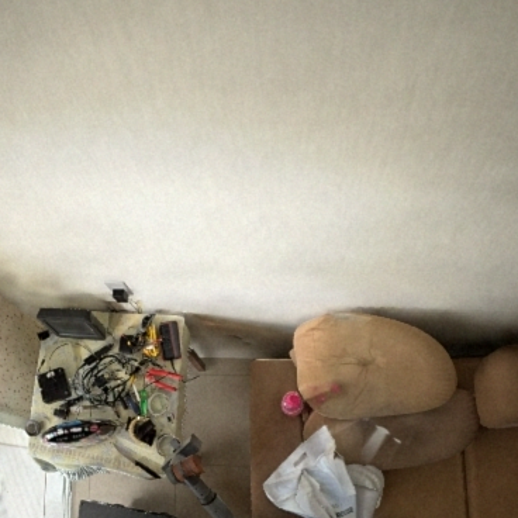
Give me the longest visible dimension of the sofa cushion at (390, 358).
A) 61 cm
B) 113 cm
A
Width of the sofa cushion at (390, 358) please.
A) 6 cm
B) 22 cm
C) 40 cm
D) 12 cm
C
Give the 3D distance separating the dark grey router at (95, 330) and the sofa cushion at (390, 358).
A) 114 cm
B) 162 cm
A
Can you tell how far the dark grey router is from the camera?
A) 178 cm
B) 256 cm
A
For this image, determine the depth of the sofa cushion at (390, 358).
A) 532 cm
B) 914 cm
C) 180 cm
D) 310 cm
C
